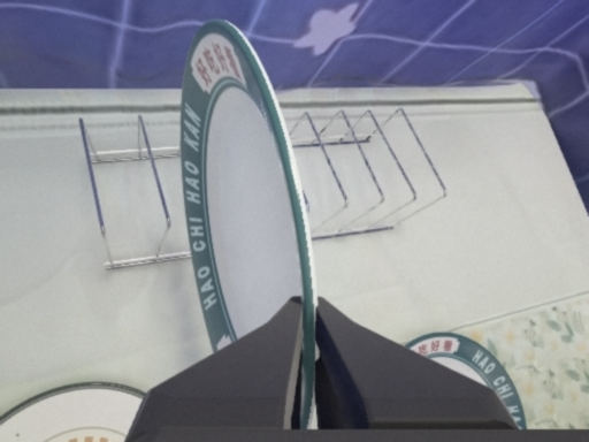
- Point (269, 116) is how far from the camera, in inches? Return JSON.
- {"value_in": 4.7}
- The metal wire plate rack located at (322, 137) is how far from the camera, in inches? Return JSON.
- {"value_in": 18.6}
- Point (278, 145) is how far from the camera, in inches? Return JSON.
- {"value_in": 4.5}
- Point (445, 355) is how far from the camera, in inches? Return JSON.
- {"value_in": 17.9}
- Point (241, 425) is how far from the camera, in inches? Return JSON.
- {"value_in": 2.0}
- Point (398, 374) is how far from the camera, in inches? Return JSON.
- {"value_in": 2.5}
